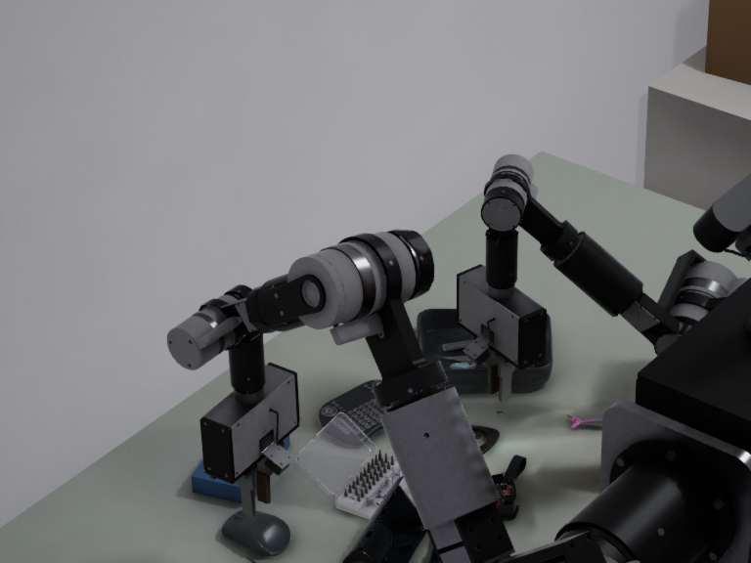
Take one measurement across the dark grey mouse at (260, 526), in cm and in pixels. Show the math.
Physical size ≈ 5.5 cm
Edges: (248, 549), (267, 513)
Apparent size = √((267 - 248)² + (549 - 513)²) = 41 px
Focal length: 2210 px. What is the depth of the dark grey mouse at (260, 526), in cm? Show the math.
Distance from the camera = focal length · physical size / apparent size = 2210 · 5.5 / 41 = 296.5 cm
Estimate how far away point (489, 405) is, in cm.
314.3
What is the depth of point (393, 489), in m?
2.879
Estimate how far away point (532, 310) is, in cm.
297.1
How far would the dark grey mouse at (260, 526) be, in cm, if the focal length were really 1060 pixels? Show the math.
Distance from the camera = focal length · physical size / apparent size = 1060 · 5.5 / 41 = 142.2 cm
